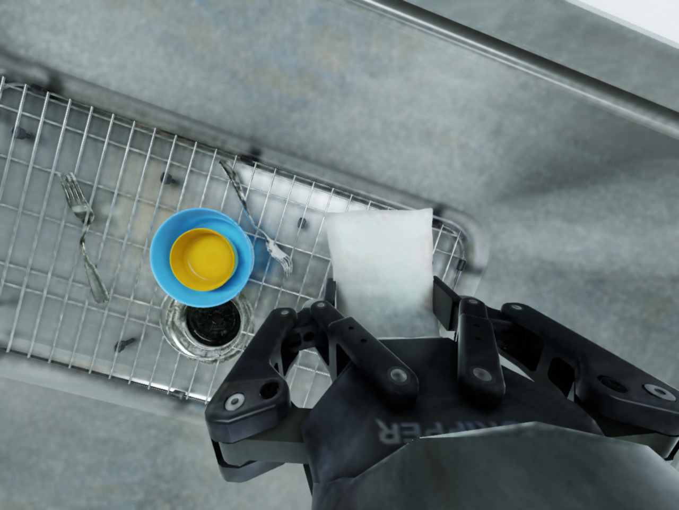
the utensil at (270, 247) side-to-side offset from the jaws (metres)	0.124 left
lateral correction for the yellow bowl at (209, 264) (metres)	0.205 left
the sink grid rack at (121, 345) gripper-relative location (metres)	0.333 left; 0.135 down; 0.090 forward
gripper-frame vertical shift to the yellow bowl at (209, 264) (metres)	0.025 down
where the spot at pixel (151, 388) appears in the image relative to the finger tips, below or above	below
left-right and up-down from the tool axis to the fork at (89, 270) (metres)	0.358 left; 0.030 down
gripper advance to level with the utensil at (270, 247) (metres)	0.123
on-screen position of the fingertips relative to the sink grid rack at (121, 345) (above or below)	above
